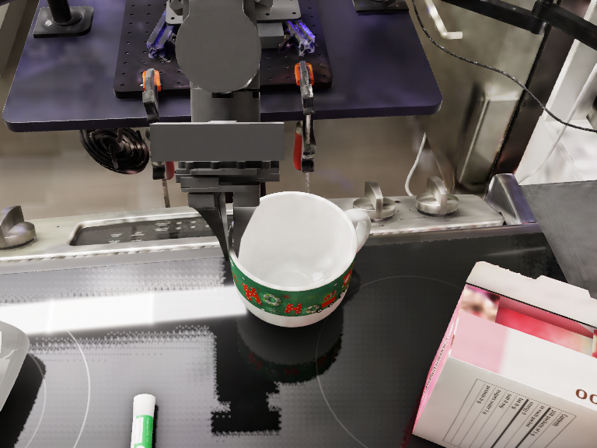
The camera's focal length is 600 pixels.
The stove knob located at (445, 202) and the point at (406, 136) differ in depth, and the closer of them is the stove knob located at (445, 202).
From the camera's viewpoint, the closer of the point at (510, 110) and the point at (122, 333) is the point at (122, 333).
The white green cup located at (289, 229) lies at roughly 639 mm from the camera.
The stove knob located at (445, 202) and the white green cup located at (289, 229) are 197 mm apart.
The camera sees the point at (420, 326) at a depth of 611 mm.
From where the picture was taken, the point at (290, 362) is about 581 mm away.
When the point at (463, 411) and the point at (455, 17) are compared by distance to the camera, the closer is the point at (463, 411).
